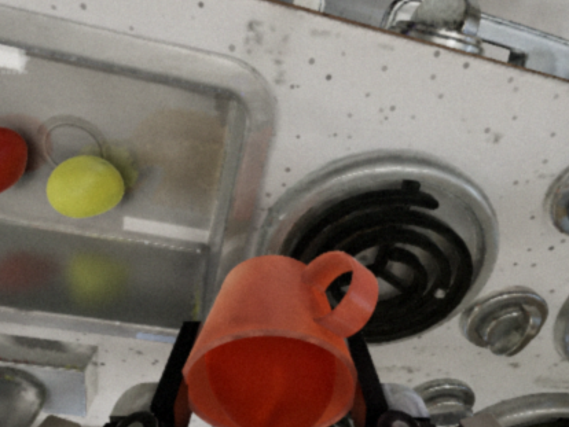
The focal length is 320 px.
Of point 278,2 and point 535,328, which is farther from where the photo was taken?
point 535,328

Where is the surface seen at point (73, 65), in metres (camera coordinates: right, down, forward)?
(-0.131, -0.093, 0.185)

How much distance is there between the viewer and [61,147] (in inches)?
8.42

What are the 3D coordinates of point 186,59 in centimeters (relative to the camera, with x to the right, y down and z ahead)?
(-4.2, -6.6, 12.7)

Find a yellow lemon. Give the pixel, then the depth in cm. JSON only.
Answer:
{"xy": [85, 176], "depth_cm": 19.3}

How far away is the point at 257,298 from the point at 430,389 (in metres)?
0.212

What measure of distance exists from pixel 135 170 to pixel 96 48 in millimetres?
114

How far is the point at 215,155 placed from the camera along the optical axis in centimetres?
22.3

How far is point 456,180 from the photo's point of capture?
15.4cm

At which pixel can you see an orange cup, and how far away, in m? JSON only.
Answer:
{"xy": [279, 291], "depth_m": 0.115}

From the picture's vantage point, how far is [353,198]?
153 millimetres

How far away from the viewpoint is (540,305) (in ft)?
0.698

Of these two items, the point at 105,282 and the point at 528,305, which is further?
the point at 105,282

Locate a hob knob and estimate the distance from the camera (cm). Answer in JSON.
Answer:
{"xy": [522, 326], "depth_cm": 20.6}

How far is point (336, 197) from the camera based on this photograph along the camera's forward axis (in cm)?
16.1

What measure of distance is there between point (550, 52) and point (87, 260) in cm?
39.7

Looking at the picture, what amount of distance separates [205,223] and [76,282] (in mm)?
94

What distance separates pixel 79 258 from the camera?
237mm

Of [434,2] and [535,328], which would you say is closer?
[434,2]

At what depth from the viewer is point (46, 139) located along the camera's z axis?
0.210 metres
